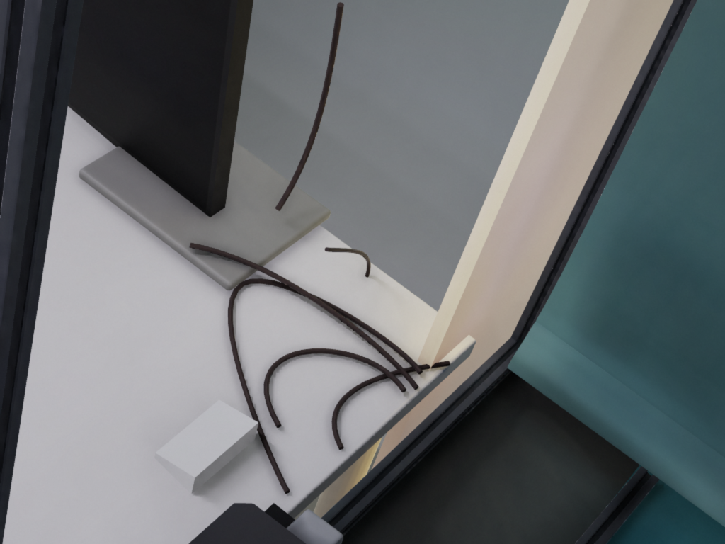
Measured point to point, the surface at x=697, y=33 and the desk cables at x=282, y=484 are 1.7 ft apart.
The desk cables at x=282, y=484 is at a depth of 4.4 ft.
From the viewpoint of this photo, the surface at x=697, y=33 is 4.0 ft away.
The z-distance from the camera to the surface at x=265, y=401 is 4.6 ft.
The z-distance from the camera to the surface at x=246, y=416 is 4.5 ft.
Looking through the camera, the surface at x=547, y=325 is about 4.7 ft away.
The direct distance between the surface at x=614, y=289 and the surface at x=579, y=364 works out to 0.3 ft.
